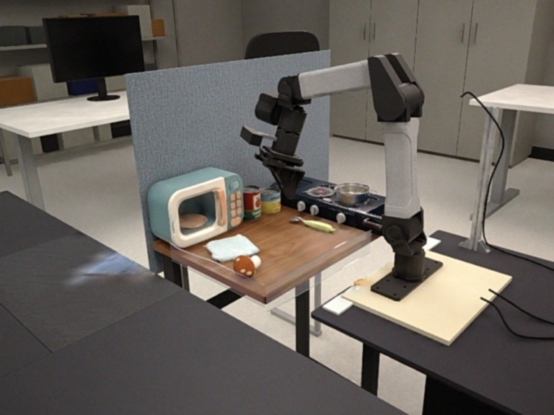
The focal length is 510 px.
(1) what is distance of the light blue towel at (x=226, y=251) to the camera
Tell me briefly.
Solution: Around 1.21 metres.
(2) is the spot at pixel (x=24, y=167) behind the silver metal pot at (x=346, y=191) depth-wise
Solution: yes
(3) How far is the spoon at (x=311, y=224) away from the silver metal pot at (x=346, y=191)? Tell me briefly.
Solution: Estimated: 0.17 metres.
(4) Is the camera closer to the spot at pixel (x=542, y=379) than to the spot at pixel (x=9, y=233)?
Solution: yes
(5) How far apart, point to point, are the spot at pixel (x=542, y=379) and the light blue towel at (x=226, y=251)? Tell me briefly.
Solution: About 0.70 metres, straight-line.
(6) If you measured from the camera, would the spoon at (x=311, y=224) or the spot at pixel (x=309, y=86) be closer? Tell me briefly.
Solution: The spot at pixel (x=309, y=86) is nearer the lens.
